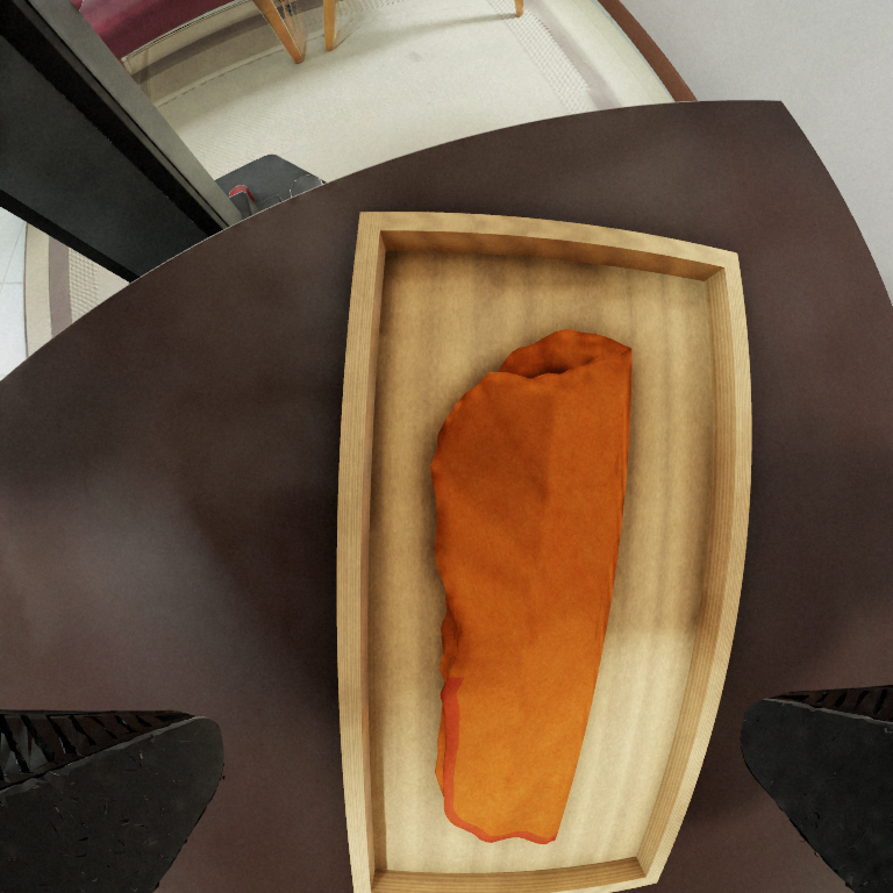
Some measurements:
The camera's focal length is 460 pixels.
The forward offset of the orange cloth at (499, 737) from the gripper's fingertips along the approach axis is 9 cm.
For the fingertips to be even with the wooden tray wall at (738, 400), the arm must advance 8 cm.
To bring the fingertips to the surface at (328, 737), the gripper must move 6 cm to the left, 7 cm down and 11 cm forward.
The off-center distance of the wooden tray wall at (738, 400) from the gripper centerline is 10 cm to the right.
The side offset from the fingertips to the surface at (757, 648) works out to 14 cm to the right.
